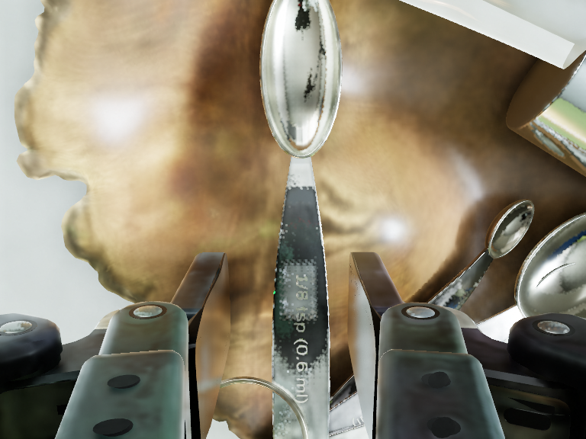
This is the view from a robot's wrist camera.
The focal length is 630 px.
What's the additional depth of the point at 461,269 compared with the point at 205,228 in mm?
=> Taking the point at 205,228 as the reference, the point at 461,269 is farther away by 27 mm.
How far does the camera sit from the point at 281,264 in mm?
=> The distance from the camera to the point at 281,264 is 149 mm.
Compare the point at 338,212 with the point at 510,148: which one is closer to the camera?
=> Of the point at 510,148 and the point at 338,212, the one nearer the lens is the point at 338,212.
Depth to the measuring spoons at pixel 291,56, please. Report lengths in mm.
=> The picture puts the measuring spoons at pixel 291,56 at a depth of 155 mm.
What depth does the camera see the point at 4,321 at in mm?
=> Looking through the camera, the point at 4,321 is about 94 mm away.
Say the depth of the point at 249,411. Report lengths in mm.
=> The camera's distance to the point at 249,411 comes out to 164 mm.
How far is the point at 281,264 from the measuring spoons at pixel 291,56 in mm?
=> In the real scene, the point at 281,264 and the measuring spoons at pixel 291,56 are separated by 51 mm, point to point.
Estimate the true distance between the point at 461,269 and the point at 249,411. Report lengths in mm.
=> The actual distance between the point at 461,269 and the point at 249,411 is close to 72 mm.
